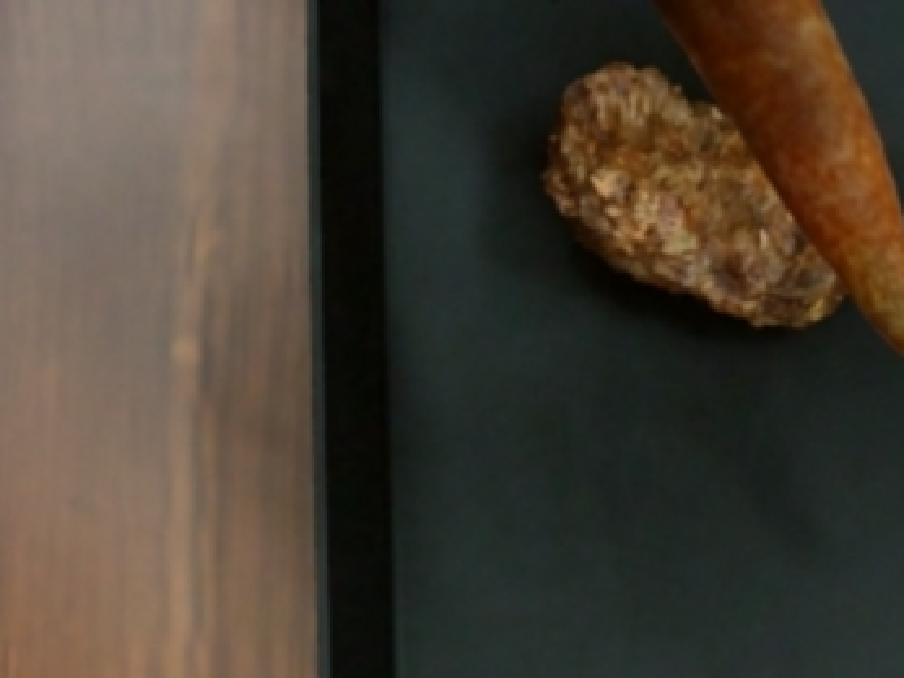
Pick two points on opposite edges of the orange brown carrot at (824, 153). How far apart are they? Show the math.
True span ≈ 1.7 cm
Edge pixels: (774, 186), (872, 123)
Apparent span = √((872 − 774)² + (186 − 123)²) = 117 px
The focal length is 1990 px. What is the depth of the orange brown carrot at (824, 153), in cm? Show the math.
Depth = focal length × true span ÷ apparent span = 1990 × 1.7 ÷ 117 = 28.9 cm
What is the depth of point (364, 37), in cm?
43.0
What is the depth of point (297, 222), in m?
0.434
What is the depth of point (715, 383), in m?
0.424
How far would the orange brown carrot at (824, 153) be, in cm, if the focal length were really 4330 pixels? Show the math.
Depth = focal length × true span ÷ apparent span = 4330 × 1.7 ÷ 117 = 62.9 cm
